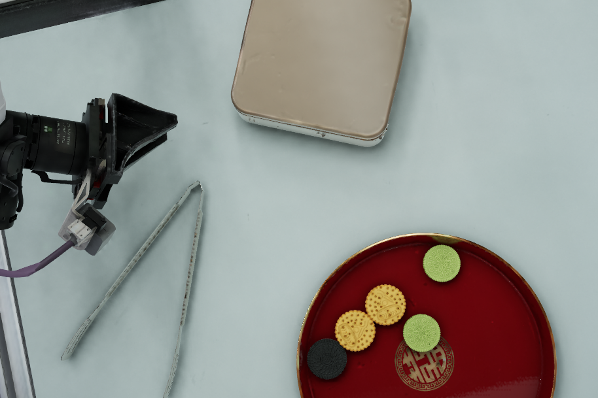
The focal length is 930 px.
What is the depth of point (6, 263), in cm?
114.8
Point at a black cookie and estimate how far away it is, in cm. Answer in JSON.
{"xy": [324, 361], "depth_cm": 109.4}
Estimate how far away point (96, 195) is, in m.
0.97
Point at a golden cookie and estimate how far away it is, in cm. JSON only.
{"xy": [355, 330], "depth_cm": 109.5}
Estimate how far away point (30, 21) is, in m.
1.18
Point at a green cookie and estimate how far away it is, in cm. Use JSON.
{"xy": [435, 261], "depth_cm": 110.5}
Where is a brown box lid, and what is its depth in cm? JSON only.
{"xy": [338, 23], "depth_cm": 108.5}
